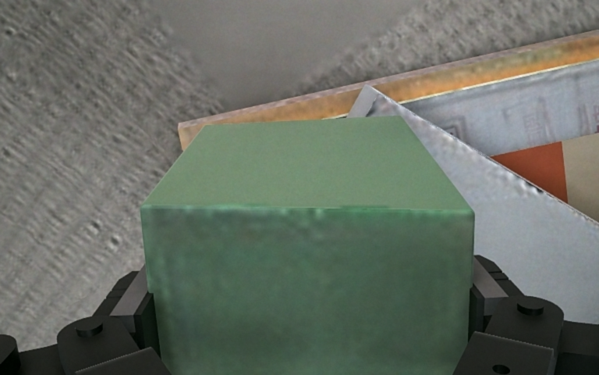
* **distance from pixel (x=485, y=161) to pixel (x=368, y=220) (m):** 0.109
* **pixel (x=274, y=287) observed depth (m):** 0.122
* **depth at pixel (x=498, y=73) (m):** 0.240
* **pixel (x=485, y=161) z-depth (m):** 0.210
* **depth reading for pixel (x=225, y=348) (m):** 0.127
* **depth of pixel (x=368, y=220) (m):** 0.117
